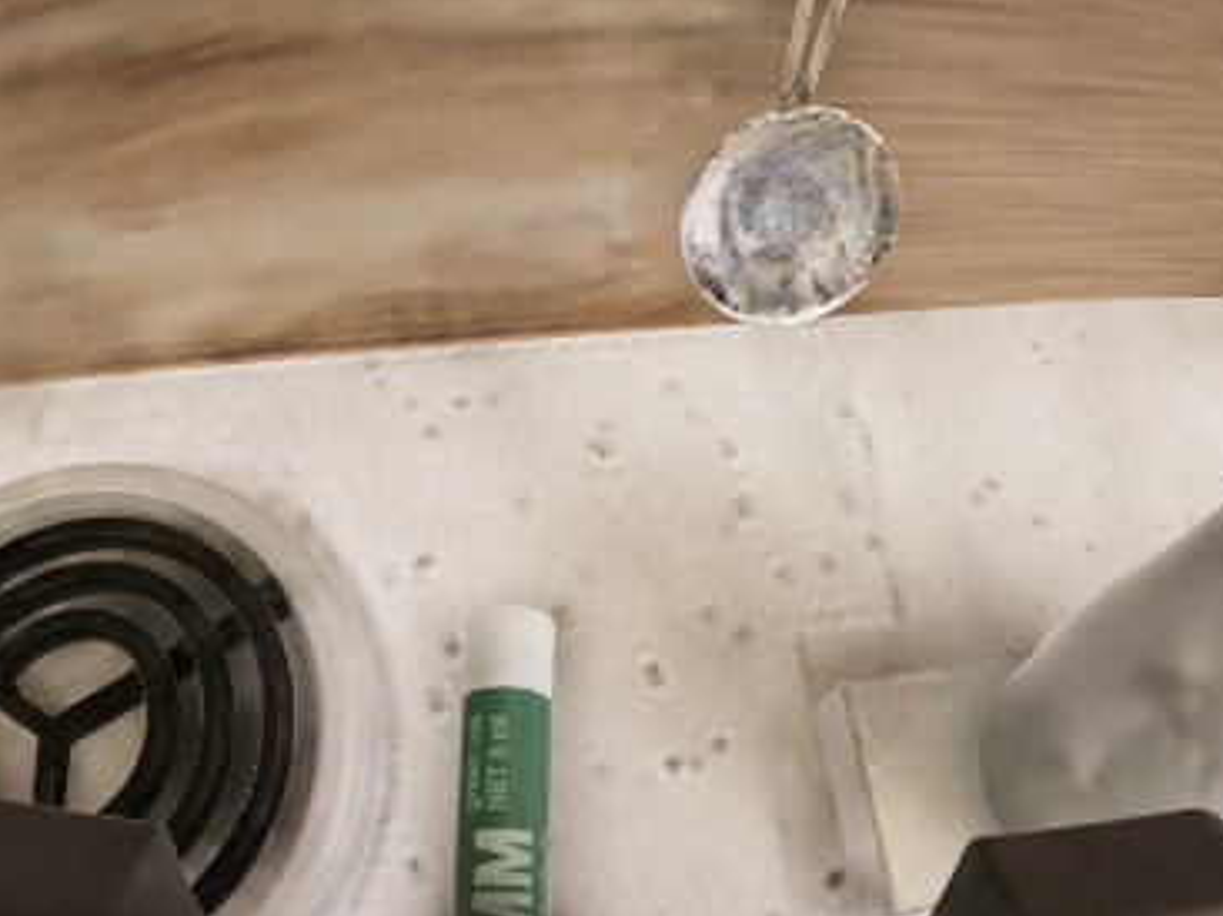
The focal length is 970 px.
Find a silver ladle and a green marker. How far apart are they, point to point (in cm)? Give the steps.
Silver ladle: at (820, 195), depth ≈ 16.1 cm
Green marker: at (516, 670), depth ≈ 17.3 cm
Offset in the image plane ≈ 10.0 cm
Depth offset = 17.3 - 16.1 = 1.2 cm
Distance = sqrt(offset in the image plane^2 + depth offset^2) = sqrt(10.0^2 + 1.2^2) = 10.1 cm
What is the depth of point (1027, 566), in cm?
20.3
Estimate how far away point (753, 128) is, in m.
0.15
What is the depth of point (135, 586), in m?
0.18
